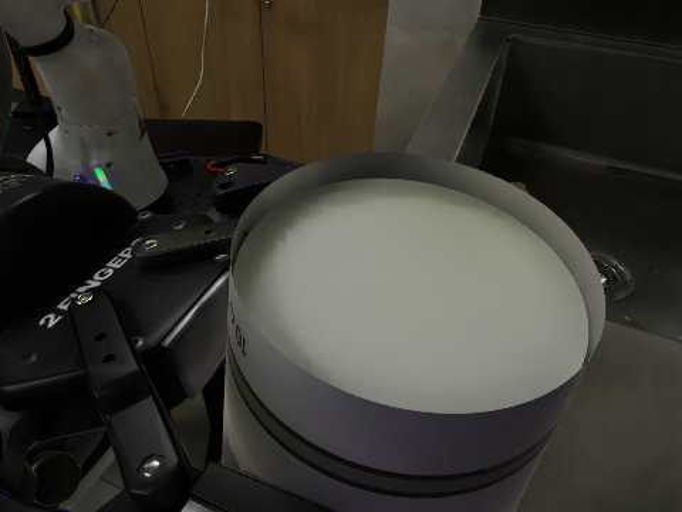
<question>Estimate depth: the spot at column 513, row 167. Tell me briefly.</question>
<answer>Close to 125.3 cm.</answer>
<question>Depth of the spot at column 566, row 194 from the viewer? Tell me briefly.</question>
<answer>Estimated at 119.2 cm.</answer>
<question>camera to the spot at column 492, row 239 longer than camera to the spot at column 674, row 379? (yes/no)</question>
<answer>No.</answer>
<question>Judge whether the spot at column 73, row 86 lies more than 50 cm away from the camera. (yes/no)</question>
<answer>Yes.</answer>
